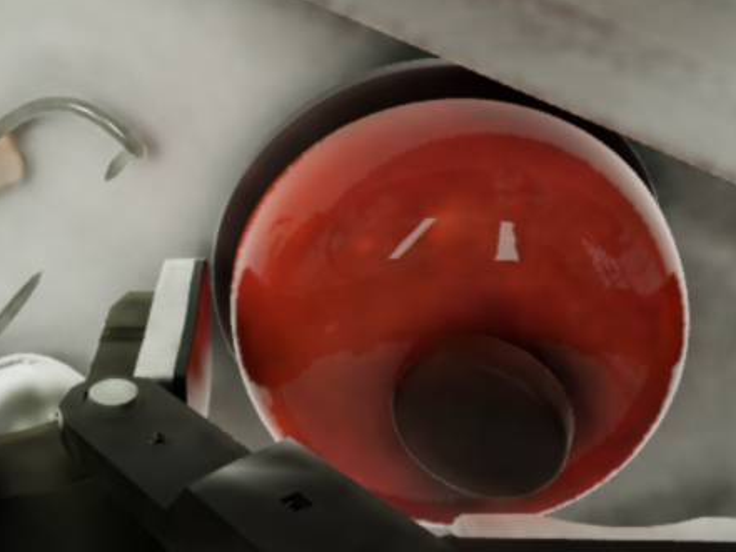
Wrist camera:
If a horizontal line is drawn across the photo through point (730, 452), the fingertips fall above it.
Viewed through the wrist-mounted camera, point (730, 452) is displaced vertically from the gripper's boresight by 4 cm down.
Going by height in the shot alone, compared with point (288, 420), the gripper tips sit higher.
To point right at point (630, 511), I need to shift 3 cm to the right and 5 cm down.
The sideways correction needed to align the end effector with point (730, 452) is 5 cm to the right.
